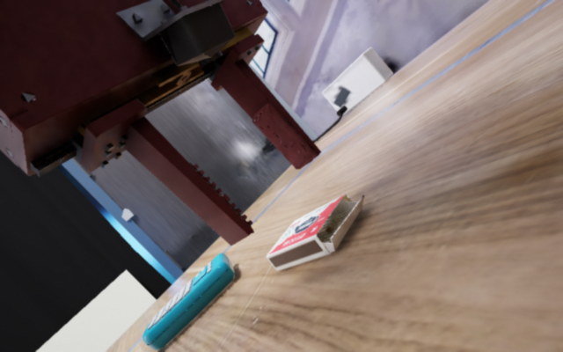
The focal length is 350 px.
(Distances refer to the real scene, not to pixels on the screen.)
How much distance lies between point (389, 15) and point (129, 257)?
151.9 cm

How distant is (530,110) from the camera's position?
0.14 meters

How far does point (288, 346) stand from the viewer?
5.22 inches

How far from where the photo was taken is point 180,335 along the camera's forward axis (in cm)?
27.2

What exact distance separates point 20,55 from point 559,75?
0.22m

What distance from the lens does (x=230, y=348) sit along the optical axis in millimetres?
174

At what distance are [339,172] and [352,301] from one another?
0.21 metres

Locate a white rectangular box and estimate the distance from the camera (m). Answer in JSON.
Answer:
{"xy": [352, 91], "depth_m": 0.733}

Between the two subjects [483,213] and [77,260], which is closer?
[483,213]

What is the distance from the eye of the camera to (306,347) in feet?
0.40

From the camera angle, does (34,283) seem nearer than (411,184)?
No

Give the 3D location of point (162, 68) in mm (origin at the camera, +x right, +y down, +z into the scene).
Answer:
(-60, -55, 176)

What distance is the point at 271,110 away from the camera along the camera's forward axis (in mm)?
209

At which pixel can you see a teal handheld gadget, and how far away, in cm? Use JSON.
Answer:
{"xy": [194, 289], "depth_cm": 27.8}

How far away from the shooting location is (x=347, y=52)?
76.3 cm

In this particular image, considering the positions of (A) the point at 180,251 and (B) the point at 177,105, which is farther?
(B) the point at 177,105

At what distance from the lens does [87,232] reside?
5.254 ft

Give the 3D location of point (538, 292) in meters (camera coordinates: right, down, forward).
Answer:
(0.054, 0.024, 0.072)

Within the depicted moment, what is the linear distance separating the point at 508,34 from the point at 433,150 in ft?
0.51
